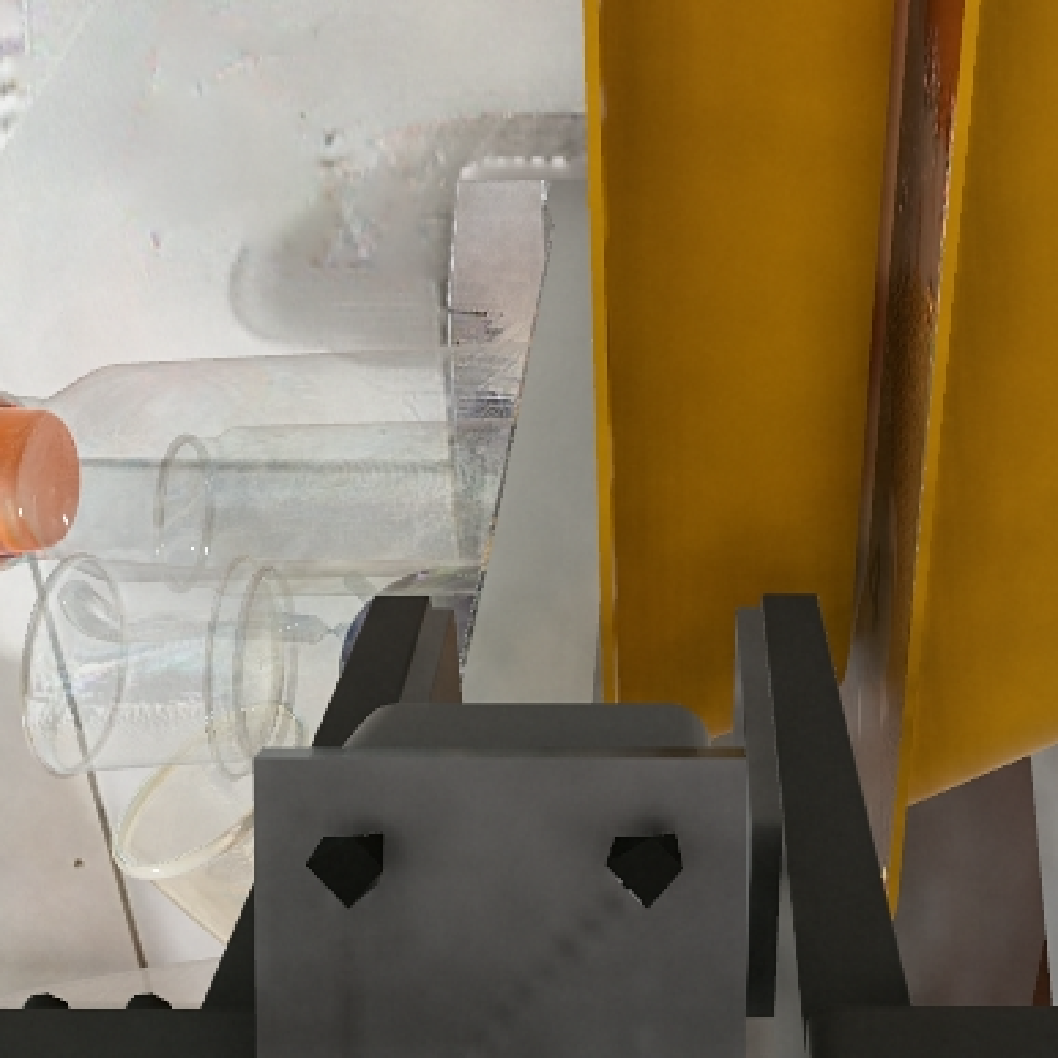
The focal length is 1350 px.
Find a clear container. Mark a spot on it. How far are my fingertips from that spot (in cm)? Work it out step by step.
Where the fingertips would meet: pixel (598, 693), depth ≈ 16.5 cm
Clear container: pixel (140, 649), depth ≈ 41.8 cm
Ahead = object depth - fingertip depth = 41.8 - 16.5 = 25.3 cm
Right of the fingertips ≈ -15.7 cm
Down from the fingertips ≈ 4.1 cm
Distance = √(ahead² + right² + down²) = √(25.3² + (-15.7)² + 4.1²) = 30.1 cm
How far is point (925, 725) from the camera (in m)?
0.182
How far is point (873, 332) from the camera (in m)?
0.171
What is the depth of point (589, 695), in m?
0.302
